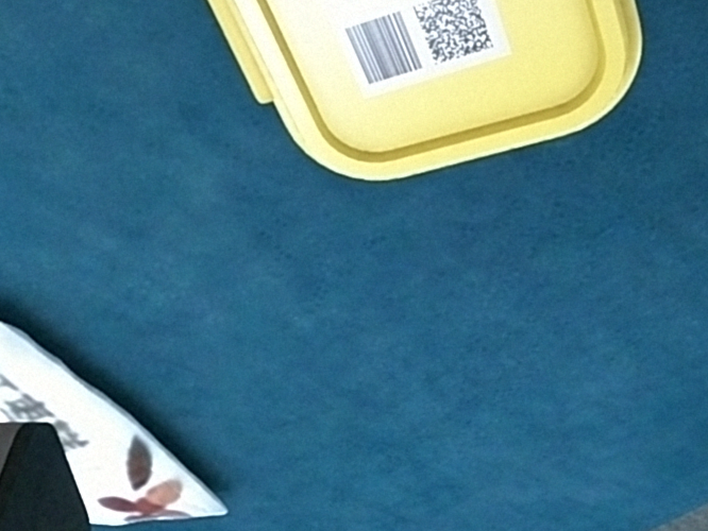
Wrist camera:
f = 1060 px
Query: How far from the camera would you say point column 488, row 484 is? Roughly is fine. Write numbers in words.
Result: thirty-nine centimetres
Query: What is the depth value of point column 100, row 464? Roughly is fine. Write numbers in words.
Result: thirty-six centimetres
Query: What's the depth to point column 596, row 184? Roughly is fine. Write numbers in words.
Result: thirty centimetres
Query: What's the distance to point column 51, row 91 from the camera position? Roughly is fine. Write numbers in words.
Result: thirty centimetres
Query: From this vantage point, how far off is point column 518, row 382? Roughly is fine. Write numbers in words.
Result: thirty-five centimetres
